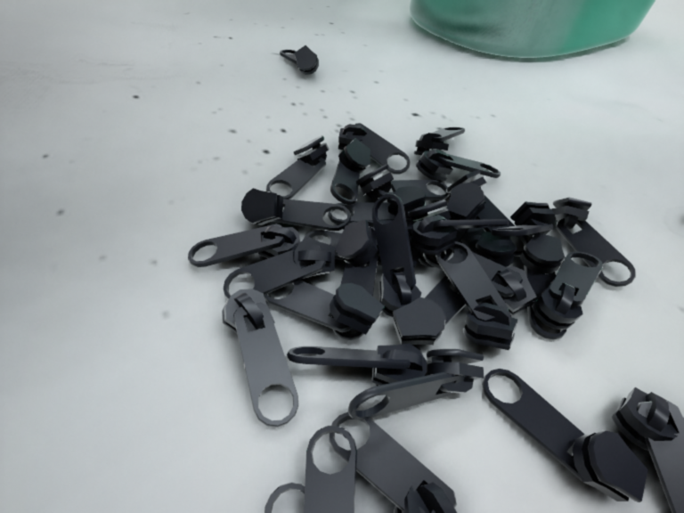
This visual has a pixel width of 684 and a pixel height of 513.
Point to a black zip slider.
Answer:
[460,378]

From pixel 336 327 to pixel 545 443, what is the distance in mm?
49

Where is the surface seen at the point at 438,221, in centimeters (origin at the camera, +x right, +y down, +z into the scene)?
(2.5, -0.9, 10.4)

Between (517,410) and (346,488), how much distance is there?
1.62 inches

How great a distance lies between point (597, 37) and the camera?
0.23 metres

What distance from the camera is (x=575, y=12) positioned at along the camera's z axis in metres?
0.21

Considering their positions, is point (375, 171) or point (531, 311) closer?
point (531, 311)

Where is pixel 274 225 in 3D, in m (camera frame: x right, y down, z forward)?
(-0.019, -0.009, 0.112)

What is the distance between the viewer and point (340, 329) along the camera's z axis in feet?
0.30

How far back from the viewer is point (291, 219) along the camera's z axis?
0.390ft

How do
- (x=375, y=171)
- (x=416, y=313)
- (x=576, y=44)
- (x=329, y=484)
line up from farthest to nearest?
(x=576, y=44)
(x=375, y=171)
(x=416, y=313)
(x=329, y=484)

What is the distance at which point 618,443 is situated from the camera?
7.6cm

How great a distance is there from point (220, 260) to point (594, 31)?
0.25 metres

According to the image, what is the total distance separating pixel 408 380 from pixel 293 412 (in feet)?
0.08

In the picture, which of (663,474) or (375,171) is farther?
(375,171)

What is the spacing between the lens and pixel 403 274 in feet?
0.33

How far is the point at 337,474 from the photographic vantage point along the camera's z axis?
0.236 feet

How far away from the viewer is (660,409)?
80 mm
